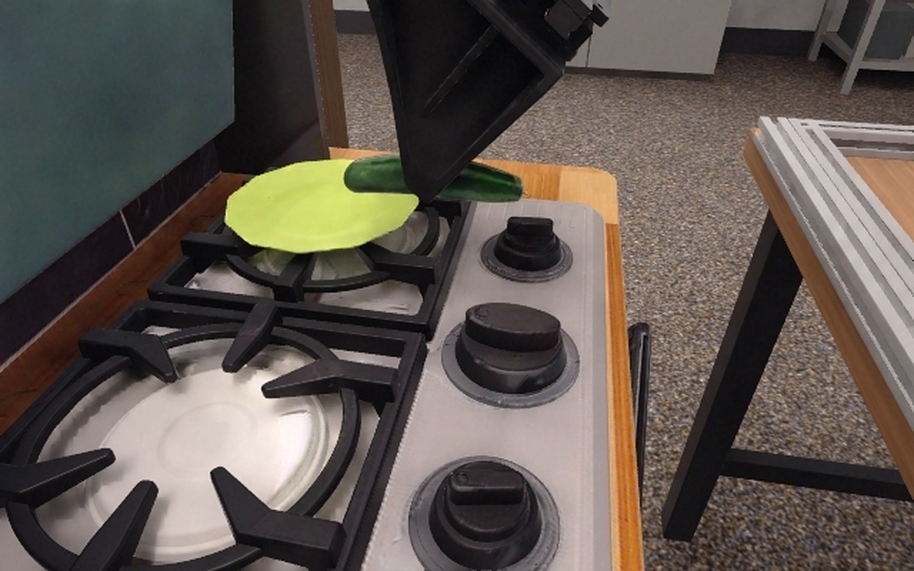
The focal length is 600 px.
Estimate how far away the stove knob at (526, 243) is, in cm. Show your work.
Actual size ≈ 3.4 cm
Opposite edges: (495, 242), (561, 245)
Size in the image = sqrt((561 - 495)^2 + (245 - 242)^2) = 66 px
Depth = focal length * actual size / size in the image = 600 * 3.4 / 66 = 30.9 cm
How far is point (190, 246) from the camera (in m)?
0.299
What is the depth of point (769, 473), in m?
0.679
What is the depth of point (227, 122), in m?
0.373
